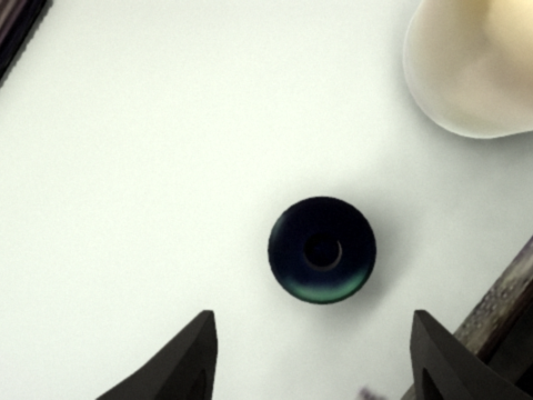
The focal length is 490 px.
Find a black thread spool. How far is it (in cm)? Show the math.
Pixel: (320, 248)
Edges: (267, 250), (376, 250)
Span in pixels = 376 - 267 = 109 px
Actual span ≈ 3.5 cm
Depth = focal length · actual span / span in pixels = 490 · 3.5 / 109 = 15.7 cm
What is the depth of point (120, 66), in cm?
18.5
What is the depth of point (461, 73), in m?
0.124
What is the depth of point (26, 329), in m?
0.190
